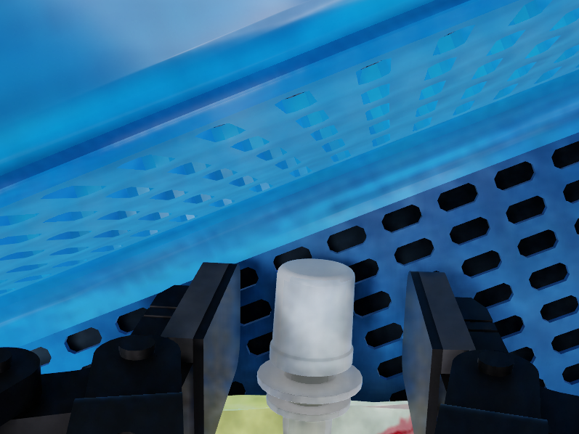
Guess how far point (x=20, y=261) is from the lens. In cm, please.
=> 11.9 centimeters
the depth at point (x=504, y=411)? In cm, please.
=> 9.9 centimeters
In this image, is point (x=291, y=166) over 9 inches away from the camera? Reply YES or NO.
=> NO
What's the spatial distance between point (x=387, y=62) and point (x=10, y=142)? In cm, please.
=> 3.5 centimeters
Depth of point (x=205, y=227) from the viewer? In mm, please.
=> 157 millimeters
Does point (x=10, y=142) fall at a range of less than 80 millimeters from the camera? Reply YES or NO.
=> YES
